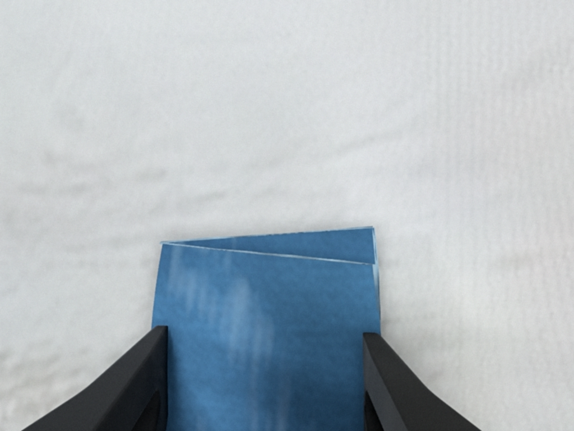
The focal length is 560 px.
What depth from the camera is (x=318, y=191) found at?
0.147 meters

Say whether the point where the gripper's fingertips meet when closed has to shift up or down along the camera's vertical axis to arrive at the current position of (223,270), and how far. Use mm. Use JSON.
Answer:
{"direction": "up", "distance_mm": 18}

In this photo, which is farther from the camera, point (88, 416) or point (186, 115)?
point (186, 115)

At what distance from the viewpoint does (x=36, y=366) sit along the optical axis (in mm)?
152

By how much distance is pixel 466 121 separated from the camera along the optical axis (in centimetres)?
14.5

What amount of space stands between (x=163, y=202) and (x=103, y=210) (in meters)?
0.016

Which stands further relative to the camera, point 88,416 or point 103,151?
point 103,151

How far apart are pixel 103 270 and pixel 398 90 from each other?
0.090m

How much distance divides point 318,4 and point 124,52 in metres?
0.051

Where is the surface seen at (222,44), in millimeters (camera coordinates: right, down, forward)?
(-16, -44, 144)

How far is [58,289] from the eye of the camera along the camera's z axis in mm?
150

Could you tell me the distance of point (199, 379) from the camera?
12.9 cm

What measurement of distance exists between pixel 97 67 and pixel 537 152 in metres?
0.115

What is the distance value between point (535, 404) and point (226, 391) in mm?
84

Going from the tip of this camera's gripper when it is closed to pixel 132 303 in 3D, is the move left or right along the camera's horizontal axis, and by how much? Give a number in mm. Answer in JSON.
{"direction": "left", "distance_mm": 36}

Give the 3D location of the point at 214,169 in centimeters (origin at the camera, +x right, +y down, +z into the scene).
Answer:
(-1.9, -1.2, 14.6)

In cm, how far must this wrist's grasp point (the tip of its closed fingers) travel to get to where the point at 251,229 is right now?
3.0

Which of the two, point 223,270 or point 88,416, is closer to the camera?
point 88,416

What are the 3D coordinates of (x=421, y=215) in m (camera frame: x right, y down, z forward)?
(0.035, 0.000, 0.147)

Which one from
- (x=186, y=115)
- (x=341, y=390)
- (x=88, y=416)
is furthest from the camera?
(x=186, y=115)

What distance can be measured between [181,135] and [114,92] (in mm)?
20

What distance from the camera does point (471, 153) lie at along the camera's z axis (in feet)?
0.477

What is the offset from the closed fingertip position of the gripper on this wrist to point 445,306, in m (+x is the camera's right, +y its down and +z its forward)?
(0.047, -0.007, 0.014)

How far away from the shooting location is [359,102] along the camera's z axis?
14.4 centimetres

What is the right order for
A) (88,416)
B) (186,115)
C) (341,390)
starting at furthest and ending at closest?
(186,115)
(341,390)
(88,416)

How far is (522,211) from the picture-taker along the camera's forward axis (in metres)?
0.146

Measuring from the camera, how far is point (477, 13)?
142mm
